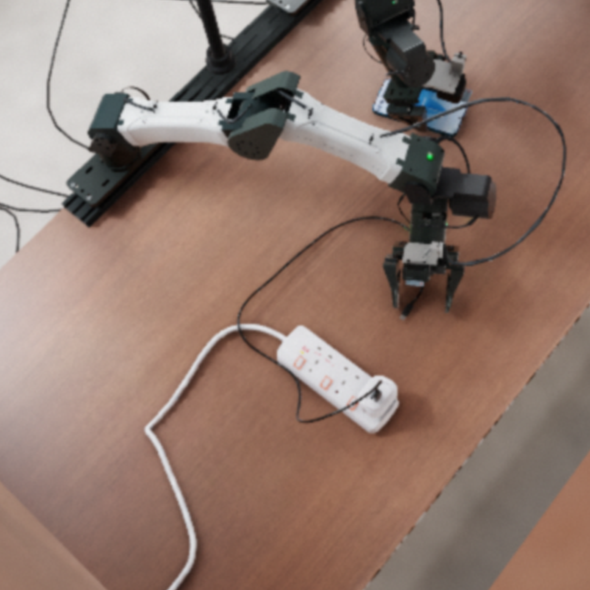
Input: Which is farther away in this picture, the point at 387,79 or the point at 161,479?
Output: the point at 387,79
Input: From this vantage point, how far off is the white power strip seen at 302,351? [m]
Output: 1.5 m
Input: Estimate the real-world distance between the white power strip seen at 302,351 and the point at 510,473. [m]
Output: 0.9 m
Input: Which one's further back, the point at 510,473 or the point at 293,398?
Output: the point at 510,473
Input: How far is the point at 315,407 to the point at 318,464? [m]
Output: 0.1 m
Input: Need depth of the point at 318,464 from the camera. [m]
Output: 1.4 m
